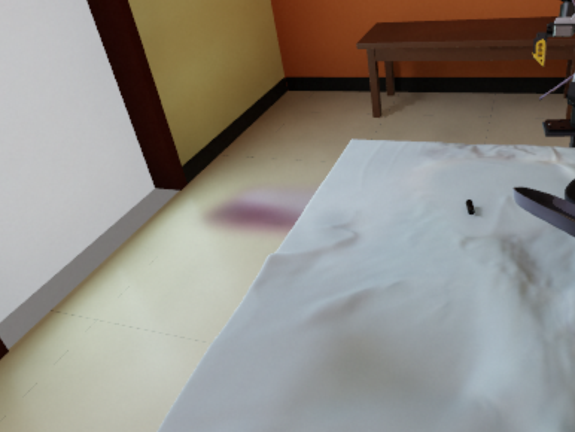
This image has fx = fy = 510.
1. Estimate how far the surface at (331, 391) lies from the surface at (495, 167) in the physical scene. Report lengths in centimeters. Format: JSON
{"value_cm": 82.3}
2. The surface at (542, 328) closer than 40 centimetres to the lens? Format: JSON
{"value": false}
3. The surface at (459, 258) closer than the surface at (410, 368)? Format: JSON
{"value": false}
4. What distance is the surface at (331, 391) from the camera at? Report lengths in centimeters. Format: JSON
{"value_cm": 88.9}
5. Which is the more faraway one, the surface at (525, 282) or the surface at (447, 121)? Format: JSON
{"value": "surface at (447, 121)"}
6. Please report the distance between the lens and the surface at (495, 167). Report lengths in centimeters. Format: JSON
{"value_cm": 136.7}
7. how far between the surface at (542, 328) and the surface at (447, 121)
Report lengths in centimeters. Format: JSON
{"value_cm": 202.9}
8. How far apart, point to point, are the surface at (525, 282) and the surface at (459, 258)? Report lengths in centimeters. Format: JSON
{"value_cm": 14.6}
